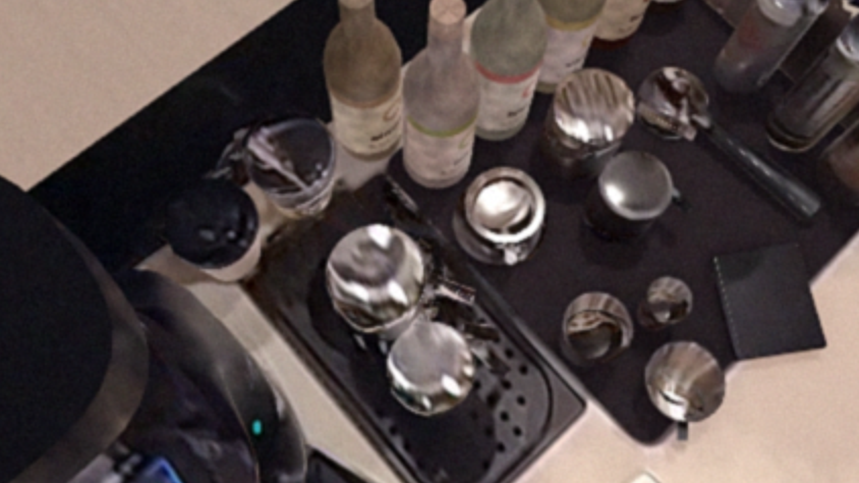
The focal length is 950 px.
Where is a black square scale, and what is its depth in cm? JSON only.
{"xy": [762, 292], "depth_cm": 90.4}
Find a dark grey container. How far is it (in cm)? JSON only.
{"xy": [642, 190], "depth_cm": 86.2}
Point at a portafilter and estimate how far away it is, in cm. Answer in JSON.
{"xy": [662, 88], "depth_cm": 96.0}
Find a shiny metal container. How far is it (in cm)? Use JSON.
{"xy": [581, 131], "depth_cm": 86.6}
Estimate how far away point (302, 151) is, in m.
0.834
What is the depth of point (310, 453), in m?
0.850
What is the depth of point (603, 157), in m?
0.910
